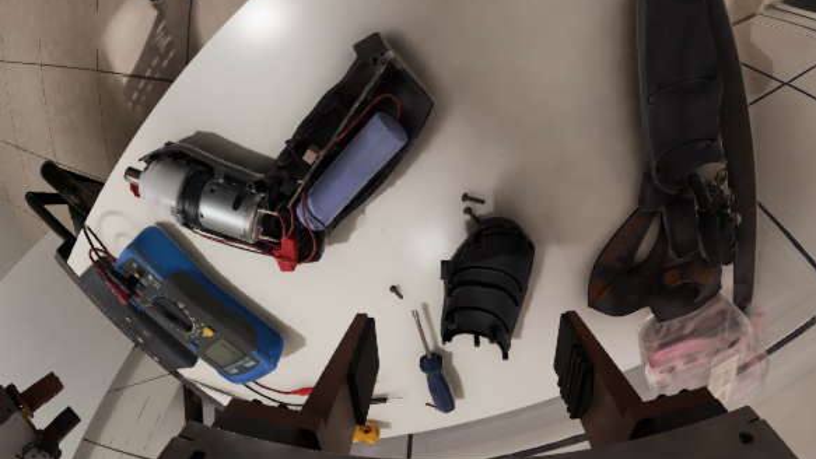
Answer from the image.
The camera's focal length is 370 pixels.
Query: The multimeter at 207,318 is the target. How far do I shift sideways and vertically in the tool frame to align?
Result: 17.5 centimeters left / 4.2 centimeters down
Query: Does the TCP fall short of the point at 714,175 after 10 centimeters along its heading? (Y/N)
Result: N
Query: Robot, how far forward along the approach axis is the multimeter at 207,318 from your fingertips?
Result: Approximately 6.3 centimeters
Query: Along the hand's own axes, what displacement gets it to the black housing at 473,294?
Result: 0.9 centimeters right / 2.3 centimeters down / 8.5 centimeters forward
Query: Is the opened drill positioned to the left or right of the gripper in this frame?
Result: Left
